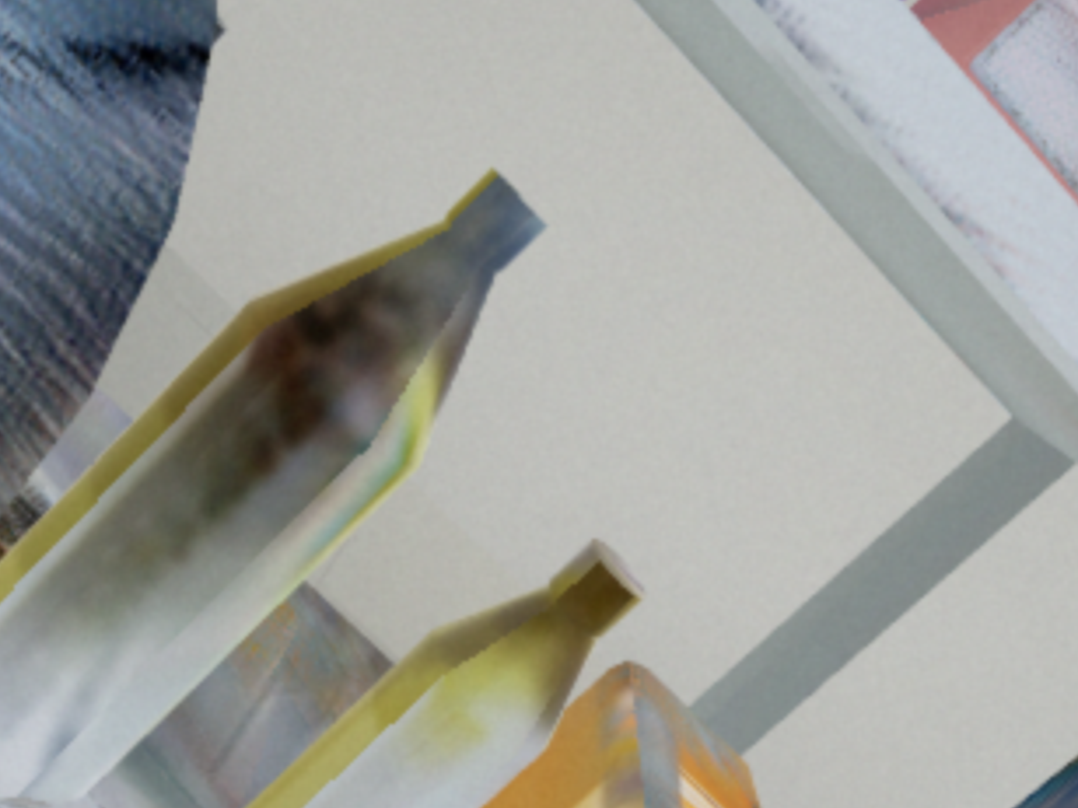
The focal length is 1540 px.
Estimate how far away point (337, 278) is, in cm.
47.9
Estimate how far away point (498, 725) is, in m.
0.515
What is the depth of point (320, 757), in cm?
54.3
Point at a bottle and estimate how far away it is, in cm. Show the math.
Position in the image: (281, 372)
Opposite edges: (154, 398), (318, 562)
Span in the image = √((318 - 154)² + (562 - 398)²) = 232 px
Real span ≈ 7.3 cm
Depth = focal length × real span / span in the image = 1540 × 7.3 / 232 = 48.5 cm
